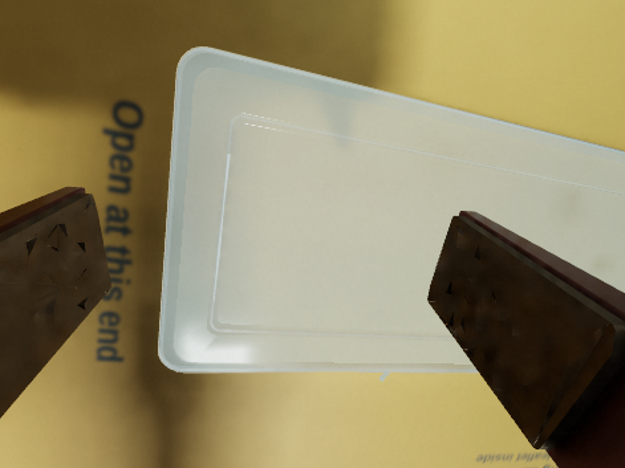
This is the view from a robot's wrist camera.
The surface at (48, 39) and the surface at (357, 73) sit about 10.6 centimetres from each other.
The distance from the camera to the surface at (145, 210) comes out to 12.0 centimetres.
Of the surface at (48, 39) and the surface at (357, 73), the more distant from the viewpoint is the surface at (357, 73).
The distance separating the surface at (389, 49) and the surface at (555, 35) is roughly 8.0 centimetres.
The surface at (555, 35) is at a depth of 16.0 centimetres.
